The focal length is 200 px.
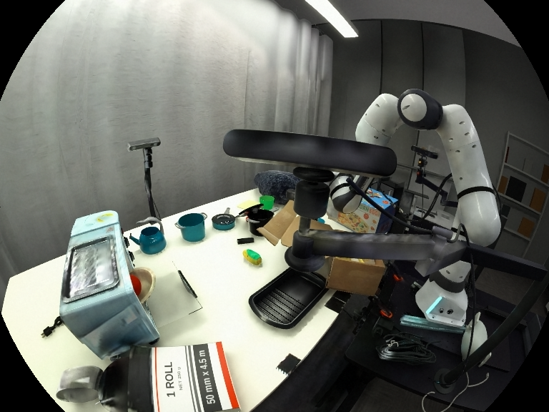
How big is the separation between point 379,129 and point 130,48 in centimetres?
124.9

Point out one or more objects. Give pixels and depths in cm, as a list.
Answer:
- silver metal tray [88,260]: 33.0 cm
- brown cardboard box [360,283]: 52.6 cm
- teal kettle [153,246]: 67.3 cm
- black grill tray [276,299]: 55.2 cm
- light blue oven [112,327]: 26.5 cm

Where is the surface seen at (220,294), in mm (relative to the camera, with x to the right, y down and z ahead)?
(-163, 267, 557)

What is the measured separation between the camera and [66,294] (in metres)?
0.222

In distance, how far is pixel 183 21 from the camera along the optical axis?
0.780 m

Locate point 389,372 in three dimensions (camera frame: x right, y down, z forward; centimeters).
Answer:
(30.7, 44.2, 34.6)

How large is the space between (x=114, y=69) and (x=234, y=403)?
136.0cm

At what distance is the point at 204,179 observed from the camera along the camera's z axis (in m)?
1.359

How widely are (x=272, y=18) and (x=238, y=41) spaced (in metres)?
0.499

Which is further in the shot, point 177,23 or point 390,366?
point 177,23

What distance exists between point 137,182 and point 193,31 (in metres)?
1.004

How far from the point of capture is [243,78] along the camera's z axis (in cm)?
129.7

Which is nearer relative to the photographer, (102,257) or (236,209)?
(102,257)

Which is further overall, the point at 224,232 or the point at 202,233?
the point at 224,232

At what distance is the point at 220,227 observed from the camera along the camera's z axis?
34.69 inches

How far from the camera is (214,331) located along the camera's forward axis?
43.5 centimetres

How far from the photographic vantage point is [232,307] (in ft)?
1.699

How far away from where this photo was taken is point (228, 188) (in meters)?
1.552
